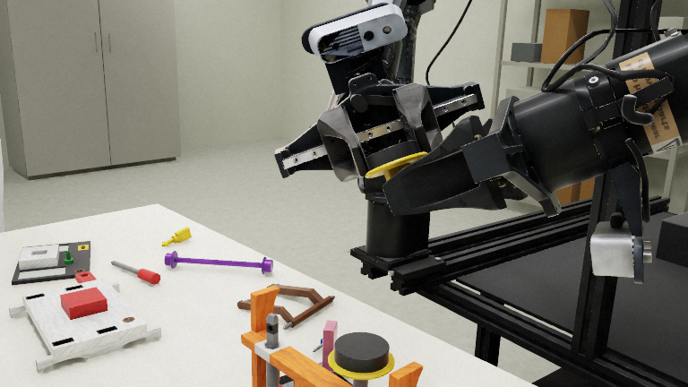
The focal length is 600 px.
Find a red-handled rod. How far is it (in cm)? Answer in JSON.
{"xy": [142, 274], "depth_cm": 88.4}
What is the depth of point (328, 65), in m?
0.498
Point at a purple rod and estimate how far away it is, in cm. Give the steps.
Pixel: (173, 258)
Endpoints: (164, 259), (273, 266)
Size in pixels = √((273 − 164)² + (266 − 259)²) = 109 px
Physical size ≈ 17.1 cm
Depth = focal length × physical size ÷ size in pixels = 600 × 17.1 ÷ 109 = 94.1 cm
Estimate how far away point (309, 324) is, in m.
0.777
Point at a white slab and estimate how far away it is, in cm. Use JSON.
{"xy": [64, 313], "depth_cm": 73.5}
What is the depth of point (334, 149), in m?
0.454
